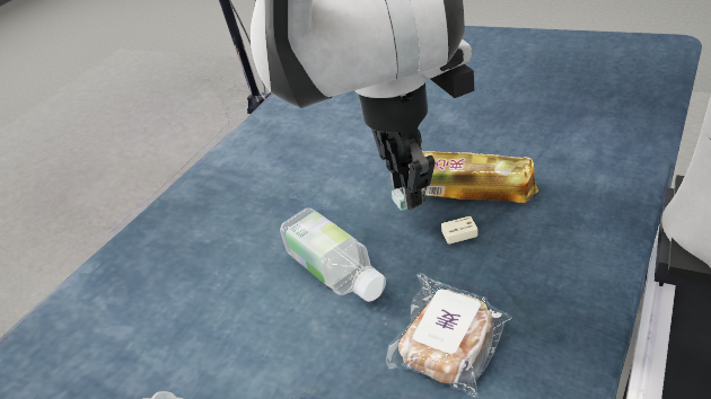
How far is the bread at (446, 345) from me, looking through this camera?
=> The depth is 57.6 cm.
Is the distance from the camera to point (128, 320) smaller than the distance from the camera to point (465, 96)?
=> Yes
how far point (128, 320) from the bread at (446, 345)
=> Around 40.0 cm.
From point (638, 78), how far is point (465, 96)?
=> It's about 28.4 cm.
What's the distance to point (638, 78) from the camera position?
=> That's 96.6 cm.
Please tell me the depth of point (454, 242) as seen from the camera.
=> 73.9 cm or so.
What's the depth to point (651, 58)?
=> Depth: 100.9 cm.
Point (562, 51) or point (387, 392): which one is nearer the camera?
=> Point (387, 392) is nearer the lens.
